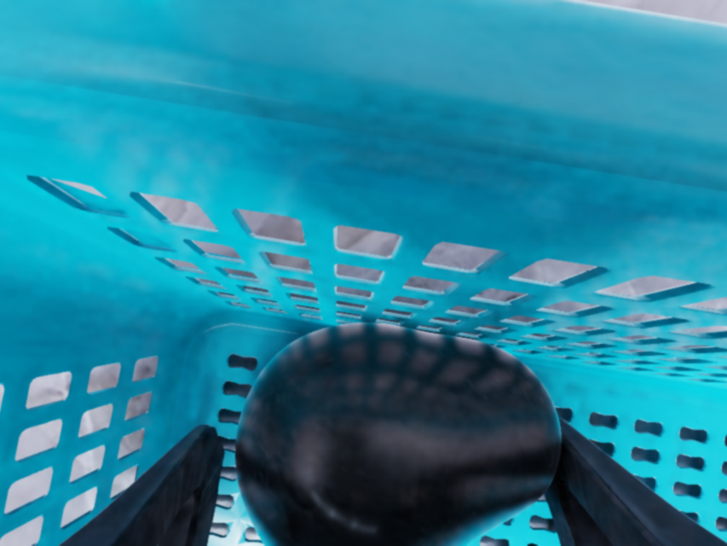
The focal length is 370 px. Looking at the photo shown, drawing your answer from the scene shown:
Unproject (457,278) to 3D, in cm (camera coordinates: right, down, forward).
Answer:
(1.2, 0.1, 4.8)

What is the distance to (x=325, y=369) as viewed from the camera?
0.239 ft

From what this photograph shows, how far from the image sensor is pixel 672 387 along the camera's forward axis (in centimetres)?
12.5

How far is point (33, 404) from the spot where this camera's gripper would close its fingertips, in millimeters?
118

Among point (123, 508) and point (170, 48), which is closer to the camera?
point (170, 48)

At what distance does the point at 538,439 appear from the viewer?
7.8 centimetres

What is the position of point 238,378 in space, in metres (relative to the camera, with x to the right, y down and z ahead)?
(-0.041, 0.034, 0.120)

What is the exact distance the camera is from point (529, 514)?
0.122m

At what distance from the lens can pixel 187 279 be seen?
7.8 cm

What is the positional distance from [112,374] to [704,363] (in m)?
0.165

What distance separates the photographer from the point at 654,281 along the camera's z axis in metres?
0.134

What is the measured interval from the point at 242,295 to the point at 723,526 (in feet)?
0.581

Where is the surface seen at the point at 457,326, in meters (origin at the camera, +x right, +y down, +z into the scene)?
(0.021, 0.012, 0.084)

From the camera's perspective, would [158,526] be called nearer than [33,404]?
Yes

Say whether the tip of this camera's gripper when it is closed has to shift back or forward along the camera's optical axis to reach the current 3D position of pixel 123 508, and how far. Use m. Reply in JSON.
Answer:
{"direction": "back", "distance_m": 0.031}

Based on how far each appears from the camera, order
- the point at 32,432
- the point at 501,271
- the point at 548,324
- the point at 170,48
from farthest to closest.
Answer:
the point at 32,432 > the point at 548,324 > the point at 501,271 > the point at 170,48

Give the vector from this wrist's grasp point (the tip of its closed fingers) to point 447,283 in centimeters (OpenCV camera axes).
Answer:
(2.6, -4.1, 3.1)

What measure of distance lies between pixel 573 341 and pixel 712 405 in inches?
3.51

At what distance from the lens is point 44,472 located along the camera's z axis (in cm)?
12.2

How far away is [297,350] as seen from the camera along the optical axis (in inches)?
3.20

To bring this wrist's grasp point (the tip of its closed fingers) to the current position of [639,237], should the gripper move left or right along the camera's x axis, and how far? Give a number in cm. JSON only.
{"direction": "right", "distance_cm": 1.9}

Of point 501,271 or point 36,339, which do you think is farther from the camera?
point 36,339

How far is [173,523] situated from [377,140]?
105 mm

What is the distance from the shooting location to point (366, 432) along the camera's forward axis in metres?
0.065

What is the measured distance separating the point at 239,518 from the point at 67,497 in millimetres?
52

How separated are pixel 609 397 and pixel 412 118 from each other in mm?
139

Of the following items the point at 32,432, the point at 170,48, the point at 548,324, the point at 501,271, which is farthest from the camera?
the point at 32,432
